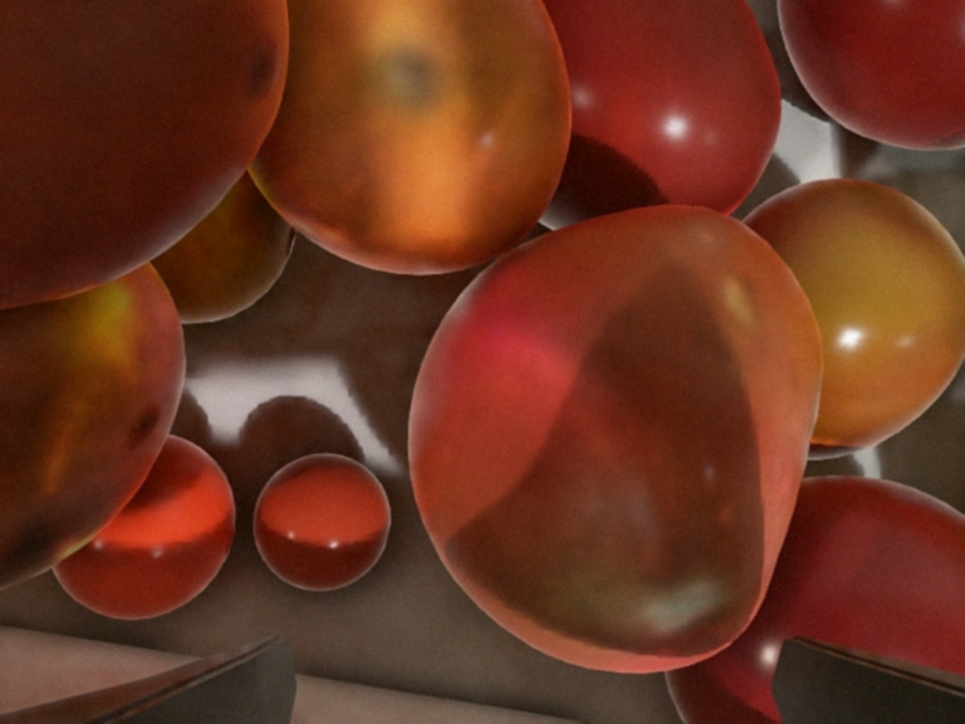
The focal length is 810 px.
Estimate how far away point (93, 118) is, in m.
0.078
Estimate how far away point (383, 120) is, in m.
0.123
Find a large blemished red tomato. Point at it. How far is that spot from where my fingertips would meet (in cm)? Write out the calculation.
Where the fingertips would meet: pixel (535, 660), depth ~ 12.1 cm
Large blemished red tomato: pixel (553, 455), depth ~ 12.1 cm
Forward = object depth - fingertip depth = 12.1 - 12.1 = 0.0 cm
Right of the fingertips ~ 0.3 cm
Down from the fingertips ~ -3.1 cm
Total distance = sqrt(forward**2 + right**2 + down**2) = sqrt(0.0**2 + 0.3**2 + (-3.1)**2) = 3.1 cm
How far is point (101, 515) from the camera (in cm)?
14.1
